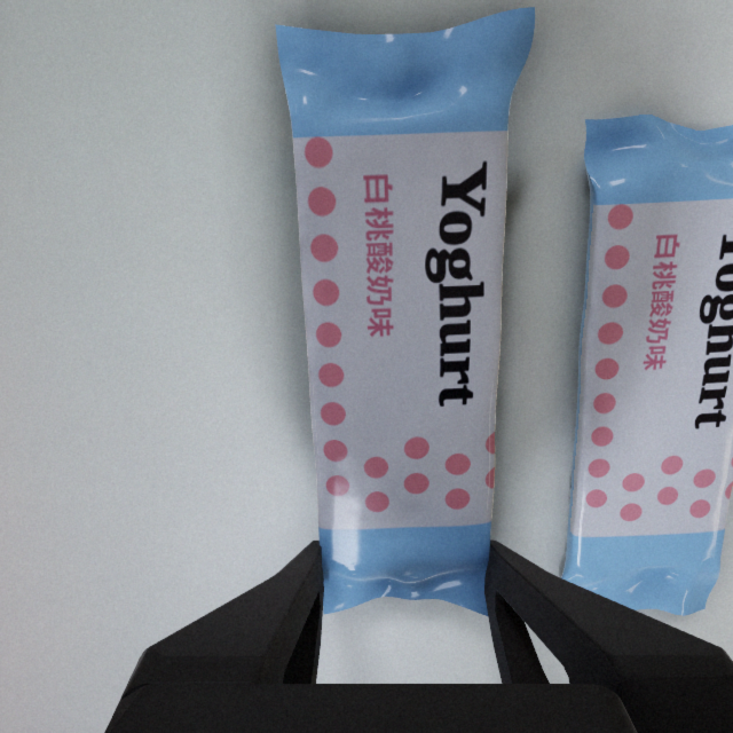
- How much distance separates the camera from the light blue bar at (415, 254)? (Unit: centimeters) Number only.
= 12.7
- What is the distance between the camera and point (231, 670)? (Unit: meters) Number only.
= 0.083
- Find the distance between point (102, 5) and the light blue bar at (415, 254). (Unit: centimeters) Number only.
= 9.2
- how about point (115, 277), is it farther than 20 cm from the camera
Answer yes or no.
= no
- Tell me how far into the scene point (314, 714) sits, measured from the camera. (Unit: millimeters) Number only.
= 78
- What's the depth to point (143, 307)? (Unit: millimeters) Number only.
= 156
